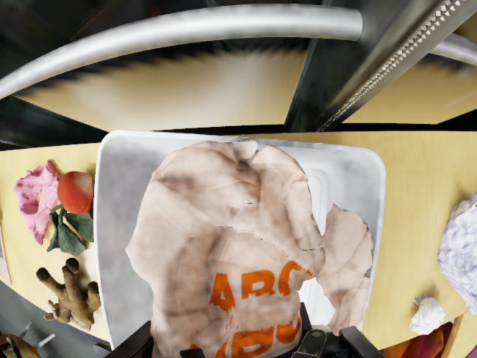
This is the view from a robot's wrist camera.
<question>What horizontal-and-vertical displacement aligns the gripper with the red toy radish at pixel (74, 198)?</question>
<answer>Move the gripper 30.9 cm left and 5.7 cm up.</answer>
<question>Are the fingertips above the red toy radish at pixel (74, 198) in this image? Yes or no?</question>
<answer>No.</answer>
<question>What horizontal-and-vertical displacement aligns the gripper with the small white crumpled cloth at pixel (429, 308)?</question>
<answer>Move the gripper 31.3 cm right and 15.3 cm down.</answer>
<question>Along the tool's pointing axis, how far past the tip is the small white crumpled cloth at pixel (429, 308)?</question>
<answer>The small white crumpled cloth at pixel (429, 308) is 13.9 cm ahead.</answer>
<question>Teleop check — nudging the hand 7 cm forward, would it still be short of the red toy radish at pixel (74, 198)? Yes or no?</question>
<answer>Yes</answer>
